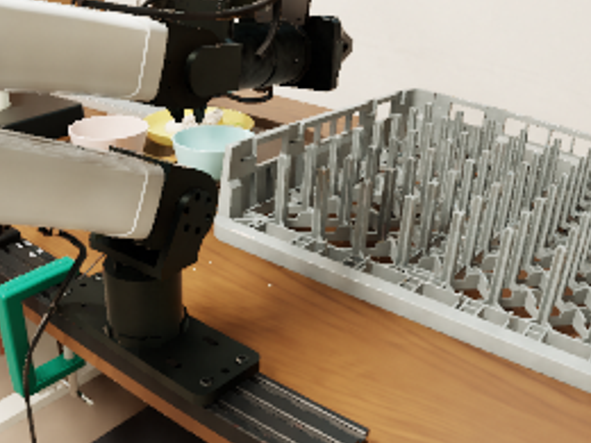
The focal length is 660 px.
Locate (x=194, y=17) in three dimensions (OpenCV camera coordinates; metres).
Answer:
(-0.066, -0.134, 0.416)

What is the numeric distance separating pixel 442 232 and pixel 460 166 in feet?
0.549

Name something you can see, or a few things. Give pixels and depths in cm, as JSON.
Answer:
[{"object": "grey dishwasher rack", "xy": [455, 216], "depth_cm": 62.2}]

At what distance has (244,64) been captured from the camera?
19.52 inches

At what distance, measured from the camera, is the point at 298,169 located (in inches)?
33.86

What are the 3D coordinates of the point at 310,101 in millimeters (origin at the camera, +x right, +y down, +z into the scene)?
(29, -242, 1314)

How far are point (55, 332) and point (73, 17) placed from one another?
33.6cm

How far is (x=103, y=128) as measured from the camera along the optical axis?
0.987 metres

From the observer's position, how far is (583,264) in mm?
712

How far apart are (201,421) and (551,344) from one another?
1.090 ft

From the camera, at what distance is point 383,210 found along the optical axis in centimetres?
73.4

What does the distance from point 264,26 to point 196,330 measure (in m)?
0.257

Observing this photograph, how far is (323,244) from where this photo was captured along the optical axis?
2.290 ft

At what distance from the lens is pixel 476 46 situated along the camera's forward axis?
106.7 centimetres

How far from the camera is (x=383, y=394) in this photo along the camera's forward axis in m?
0.517

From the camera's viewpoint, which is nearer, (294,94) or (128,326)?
(128,326)
